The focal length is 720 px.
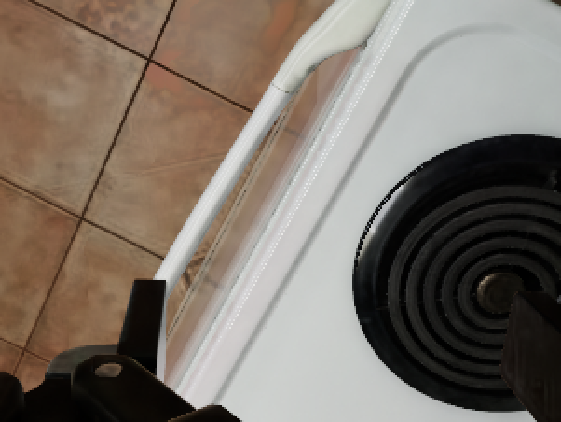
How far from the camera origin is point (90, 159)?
140.0 cm

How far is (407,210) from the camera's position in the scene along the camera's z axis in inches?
18.01

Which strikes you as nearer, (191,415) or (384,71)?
(191,415)

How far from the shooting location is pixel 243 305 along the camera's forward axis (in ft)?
1.598

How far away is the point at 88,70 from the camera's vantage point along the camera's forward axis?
1343 mm

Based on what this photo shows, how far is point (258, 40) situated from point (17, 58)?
462 mm

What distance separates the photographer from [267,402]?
51.8 centimetres

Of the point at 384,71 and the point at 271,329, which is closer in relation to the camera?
the point at 384,71

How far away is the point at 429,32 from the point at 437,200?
10.5cm

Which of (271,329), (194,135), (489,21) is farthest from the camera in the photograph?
(194,135)

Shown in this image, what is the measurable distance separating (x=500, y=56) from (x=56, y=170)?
1135 mm

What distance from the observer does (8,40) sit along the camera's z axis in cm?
133.2

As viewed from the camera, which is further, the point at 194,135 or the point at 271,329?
the point at 194,135

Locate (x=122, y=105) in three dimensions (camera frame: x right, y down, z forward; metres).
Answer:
(-0.303, -0.202, 1.361)

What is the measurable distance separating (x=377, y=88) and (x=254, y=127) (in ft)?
0.375

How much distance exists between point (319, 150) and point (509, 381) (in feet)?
1.011

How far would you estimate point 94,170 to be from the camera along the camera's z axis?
4.615ft

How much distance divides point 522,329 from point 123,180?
1304 millimetres

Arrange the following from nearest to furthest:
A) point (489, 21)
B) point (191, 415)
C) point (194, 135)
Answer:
point (191, 415)
point (489, 21)
point (194, 135)

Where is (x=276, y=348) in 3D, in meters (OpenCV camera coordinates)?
(-0.003, 0.096, 0.503)

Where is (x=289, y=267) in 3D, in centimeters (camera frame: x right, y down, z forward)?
(0.6, 3.8, 47.6)

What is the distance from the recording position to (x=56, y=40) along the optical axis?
4.356ft

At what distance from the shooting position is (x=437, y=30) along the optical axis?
0.424 metres
